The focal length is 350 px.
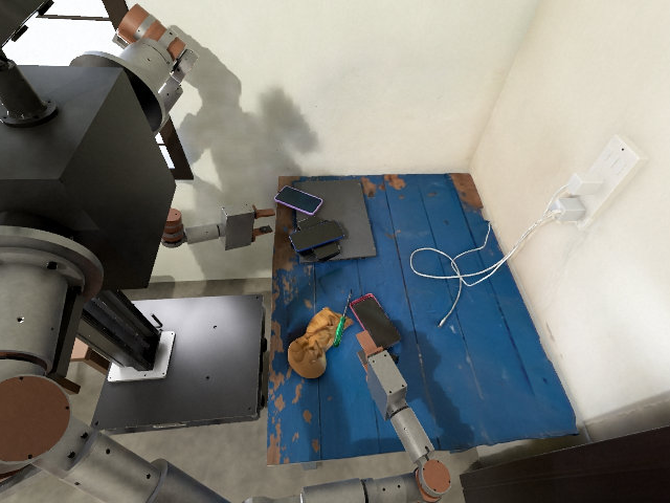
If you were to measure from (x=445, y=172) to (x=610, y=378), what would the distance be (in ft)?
3.124

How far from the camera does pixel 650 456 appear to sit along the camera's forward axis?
563mm

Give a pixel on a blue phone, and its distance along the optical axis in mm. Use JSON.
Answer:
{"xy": [334, 228], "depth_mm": 1135}

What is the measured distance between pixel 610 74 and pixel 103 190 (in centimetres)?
102.8

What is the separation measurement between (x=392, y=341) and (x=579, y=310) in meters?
0.490

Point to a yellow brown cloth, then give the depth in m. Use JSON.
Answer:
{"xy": [308, 363], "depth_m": 0.911}

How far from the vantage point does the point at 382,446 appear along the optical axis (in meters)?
0.818

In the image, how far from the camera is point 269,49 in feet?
3.350

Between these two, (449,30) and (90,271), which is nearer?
(90,271)

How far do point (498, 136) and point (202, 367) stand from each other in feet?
4.426

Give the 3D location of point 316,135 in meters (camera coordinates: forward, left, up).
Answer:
(1.264, 0.061, 0.418)

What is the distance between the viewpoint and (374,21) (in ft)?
3.203

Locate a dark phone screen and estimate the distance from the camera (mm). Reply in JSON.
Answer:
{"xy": [380, 326], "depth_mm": 982}

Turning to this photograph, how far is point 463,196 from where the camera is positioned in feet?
4.357

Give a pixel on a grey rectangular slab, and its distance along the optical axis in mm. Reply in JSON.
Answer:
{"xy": [345, 198], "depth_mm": 1273}

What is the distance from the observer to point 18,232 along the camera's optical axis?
445 millimetres

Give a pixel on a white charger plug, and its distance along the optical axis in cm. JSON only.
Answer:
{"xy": [566, 206], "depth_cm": 78.9}

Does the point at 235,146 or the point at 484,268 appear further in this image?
the point at 235,146

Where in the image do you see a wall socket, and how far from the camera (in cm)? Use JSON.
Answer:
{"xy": [612, 178], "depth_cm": 71.2}

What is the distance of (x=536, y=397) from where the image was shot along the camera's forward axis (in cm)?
88.5

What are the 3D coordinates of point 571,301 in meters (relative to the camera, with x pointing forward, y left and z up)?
(0.881, -0.629, -0.132)

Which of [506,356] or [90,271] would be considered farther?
[506,356]

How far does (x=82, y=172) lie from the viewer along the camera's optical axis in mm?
515
